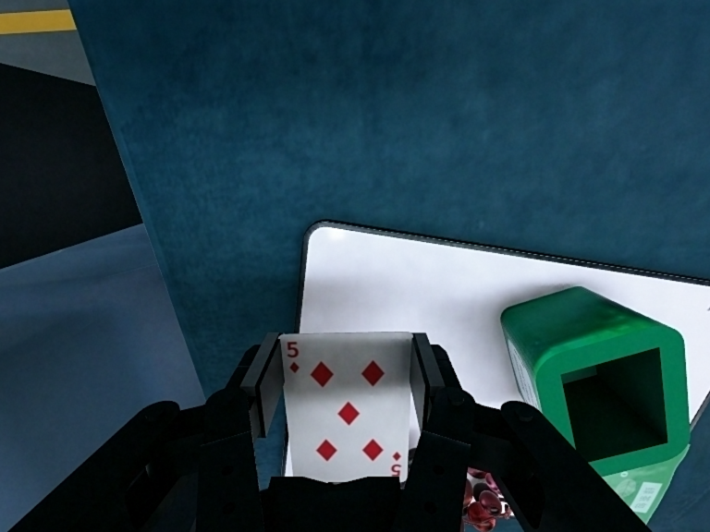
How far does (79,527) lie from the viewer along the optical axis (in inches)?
2.79

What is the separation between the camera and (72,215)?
0.973 feet

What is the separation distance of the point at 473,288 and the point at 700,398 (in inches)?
7.39

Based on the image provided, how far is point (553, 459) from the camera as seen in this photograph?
0.268 feet

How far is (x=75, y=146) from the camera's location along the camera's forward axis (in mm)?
307

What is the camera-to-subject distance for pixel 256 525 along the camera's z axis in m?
0.064

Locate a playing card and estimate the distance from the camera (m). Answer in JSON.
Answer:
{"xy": [333, 386], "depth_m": 0.147}

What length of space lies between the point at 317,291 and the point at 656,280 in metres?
0.211

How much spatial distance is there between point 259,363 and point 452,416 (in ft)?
0.226

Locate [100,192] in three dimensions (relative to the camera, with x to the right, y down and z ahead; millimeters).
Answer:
(-247, -71, 329)

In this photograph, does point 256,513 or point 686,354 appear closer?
point 256,513

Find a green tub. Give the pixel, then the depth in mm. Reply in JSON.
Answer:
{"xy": [624, 372], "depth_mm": 184}

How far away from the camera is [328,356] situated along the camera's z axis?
141 millimetres

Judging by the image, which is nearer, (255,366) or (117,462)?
(117,462)

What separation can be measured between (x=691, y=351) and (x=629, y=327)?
12.3cm

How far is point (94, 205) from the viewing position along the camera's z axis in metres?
0.321

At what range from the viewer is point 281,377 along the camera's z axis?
5.51 inches

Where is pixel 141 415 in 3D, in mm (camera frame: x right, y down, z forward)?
(-62, 43, 98)

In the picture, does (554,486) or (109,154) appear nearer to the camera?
(554,486)
